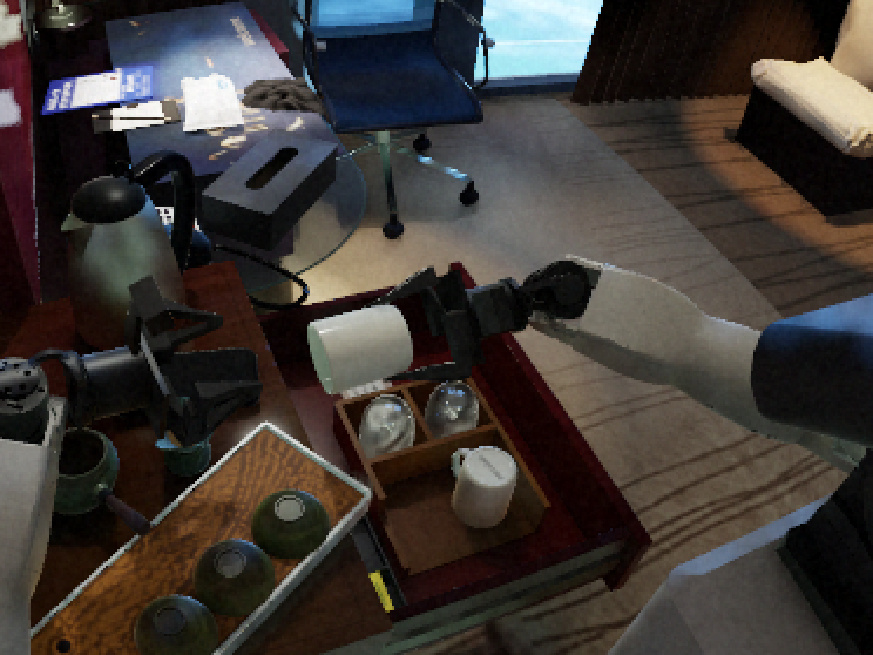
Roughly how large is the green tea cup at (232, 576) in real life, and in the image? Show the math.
Real size: about 7.6 cm
Edges: (205, 549), (261, 605)
Size in the image = sqrt((261 - 205)^2 + (605 - 549)^2) = 79 px
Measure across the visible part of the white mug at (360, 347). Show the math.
Real size: about 7.3 cm
Edges: (351, 312), (370, 382)
Size in the image = sqrt((370 - 351)^2 + (382 - 312)^2) = 73 px
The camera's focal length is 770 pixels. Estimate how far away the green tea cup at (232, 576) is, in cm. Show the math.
Distance = focal length * real size / size in the image = 770 * 7.6 / 79 = 74.1 cm
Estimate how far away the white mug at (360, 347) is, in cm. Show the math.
Distance = focal length * real size / size in the image = 770 * 7.3 / 73 = 77.0 cm
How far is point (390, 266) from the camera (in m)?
2.456
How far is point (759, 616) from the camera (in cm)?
23.7
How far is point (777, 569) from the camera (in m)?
0.250
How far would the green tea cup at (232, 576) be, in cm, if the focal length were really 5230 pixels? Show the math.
Distance = focal length * real size / size in the image = 5230 * 7.6 / 79 = 503.1 cm
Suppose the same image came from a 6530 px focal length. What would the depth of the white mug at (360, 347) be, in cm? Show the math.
Distance = focal length * real size / size in the image = 6530 * 7.3 / 73 = 653.0 cm
